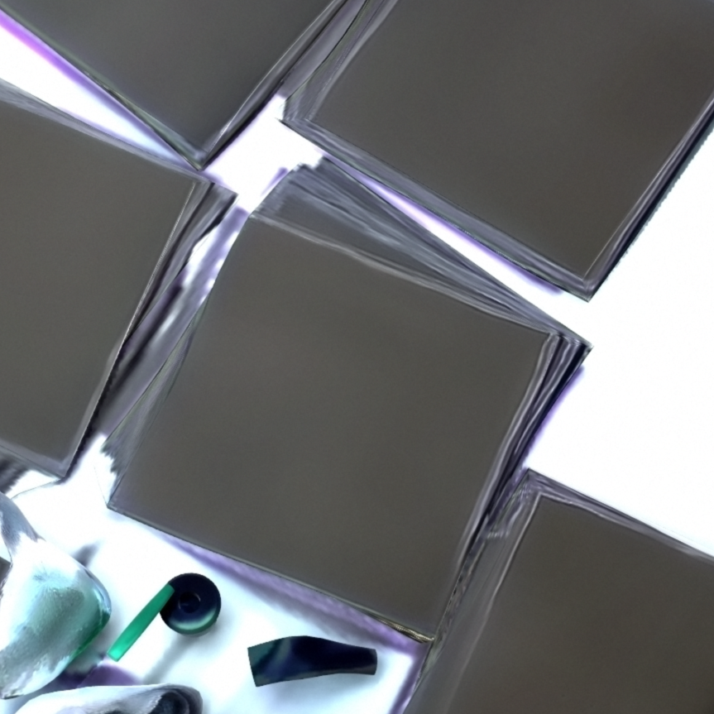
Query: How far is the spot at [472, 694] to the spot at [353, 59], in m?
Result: 0.40 metres.
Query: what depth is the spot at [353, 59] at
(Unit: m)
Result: 1.58 metres.
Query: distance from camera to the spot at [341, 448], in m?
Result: 1.50 metres.
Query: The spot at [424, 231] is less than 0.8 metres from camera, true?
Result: No.
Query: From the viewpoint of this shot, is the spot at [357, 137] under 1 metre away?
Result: No.
